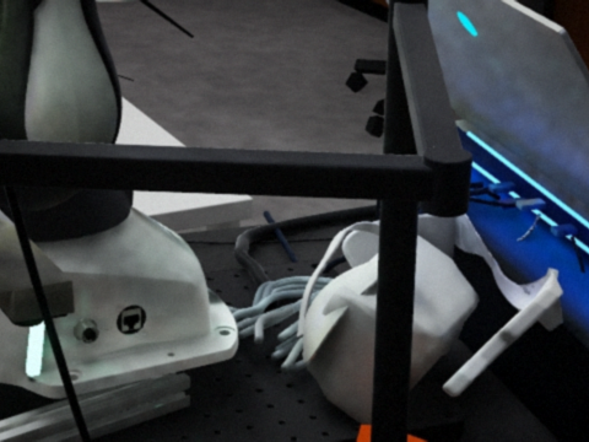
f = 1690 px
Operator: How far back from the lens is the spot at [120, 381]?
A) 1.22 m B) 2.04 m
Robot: A
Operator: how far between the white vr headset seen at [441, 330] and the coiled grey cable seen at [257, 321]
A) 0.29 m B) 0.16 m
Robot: B
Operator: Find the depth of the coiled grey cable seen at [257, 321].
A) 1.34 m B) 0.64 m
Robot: A
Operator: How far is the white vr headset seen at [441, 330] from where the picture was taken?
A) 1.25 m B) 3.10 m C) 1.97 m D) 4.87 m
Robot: A
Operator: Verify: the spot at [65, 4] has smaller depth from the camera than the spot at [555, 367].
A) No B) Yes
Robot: B
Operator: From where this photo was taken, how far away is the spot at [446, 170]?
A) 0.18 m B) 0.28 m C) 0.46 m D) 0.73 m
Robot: D
